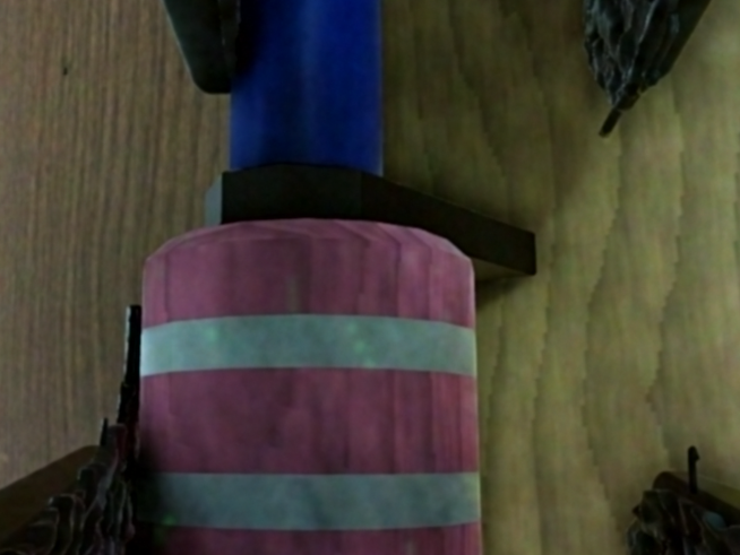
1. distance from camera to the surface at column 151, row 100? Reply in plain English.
The surface at column 151, row 100 lies at roughly 28.1 cm from the camera.
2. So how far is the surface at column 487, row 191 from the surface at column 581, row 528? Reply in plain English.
The segment joining the surface at column 487, row 191 and the surface at column 581, row 528 has a length of 3.8 cm.
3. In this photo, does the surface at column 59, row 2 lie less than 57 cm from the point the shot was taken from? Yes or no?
Yes
